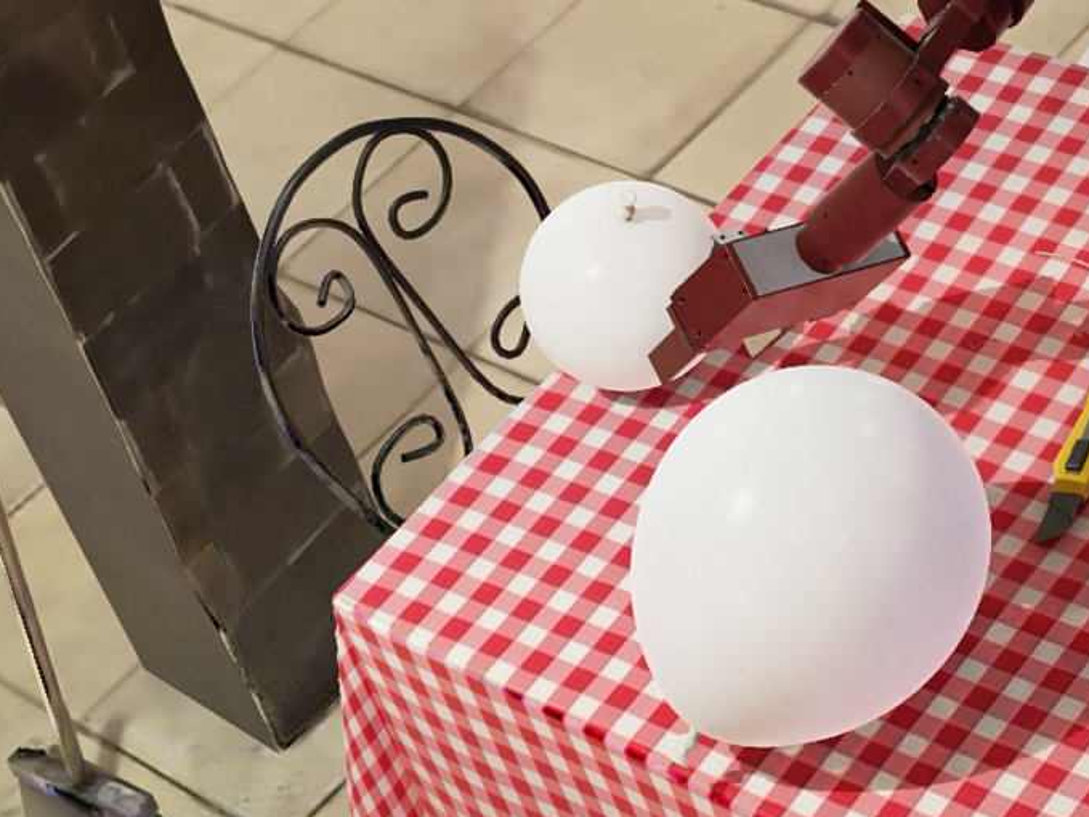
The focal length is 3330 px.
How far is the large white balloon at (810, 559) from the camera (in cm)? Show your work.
Physical size ≈ 22.0 cm
Edge pixels: (773, 372), (845, 731)
Apparent size = √((845 - 773)² + (731 - 372)²) = 366 px
Depth = focal length × physical size / apparent size = 3330 × 22.0 / 366 = 200.2 cm
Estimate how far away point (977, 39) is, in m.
2.075
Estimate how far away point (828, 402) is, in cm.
197.1
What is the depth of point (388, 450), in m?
2.629
